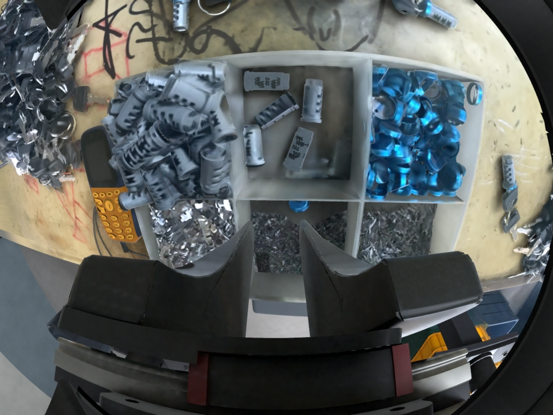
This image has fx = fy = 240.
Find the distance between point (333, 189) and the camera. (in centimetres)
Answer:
about 16.6 centimetres
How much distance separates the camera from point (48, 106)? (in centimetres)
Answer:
about 15.4 centimetres
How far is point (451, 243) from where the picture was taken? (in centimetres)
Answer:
about 15.6 centimetres
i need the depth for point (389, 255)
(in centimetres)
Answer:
about 20.0 centimetres
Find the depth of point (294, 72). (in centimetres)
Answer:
about 15.3 centimetres
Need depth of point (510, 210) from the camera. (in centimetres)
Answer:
about 15.9 centimetres
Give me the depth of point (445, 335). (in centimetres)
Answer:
about 38.1 centimetres
